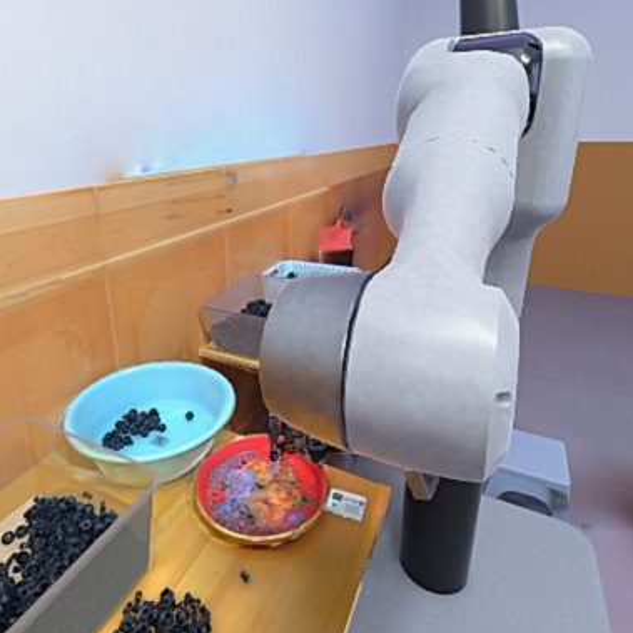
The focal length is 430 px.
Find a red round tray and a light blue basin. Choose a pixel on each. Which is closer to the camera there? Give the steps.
Red round tray: pixel (291, 516), depth ≈ 67.9 cm
Light blue basin: pixel (107, 405), depth ≈ 89.1 cm
Compare the depths: 67.9 < 89.1
Closer to the camera: red round tray
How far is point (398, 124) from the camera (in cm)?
41.5
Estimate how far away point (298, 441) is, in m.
0.636
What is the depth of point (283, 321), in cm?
20.8
